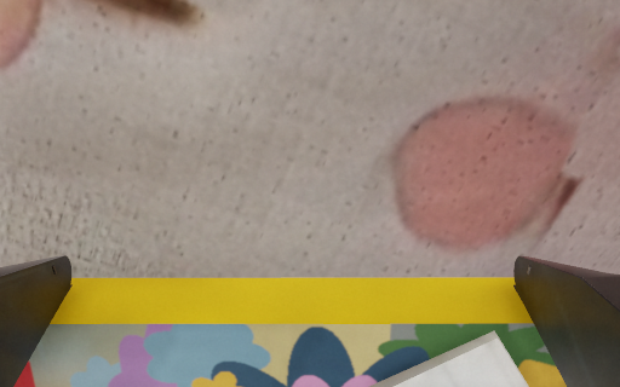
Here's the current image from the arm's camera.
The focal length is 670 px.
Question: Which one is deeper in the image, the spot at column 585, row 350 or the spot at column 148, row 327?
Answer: the spot at column 148, row 327

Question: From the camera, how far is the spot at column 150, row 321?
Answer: 134 millimetres

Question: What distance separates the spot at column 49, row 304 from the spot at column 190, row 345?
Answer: 29 millimetres

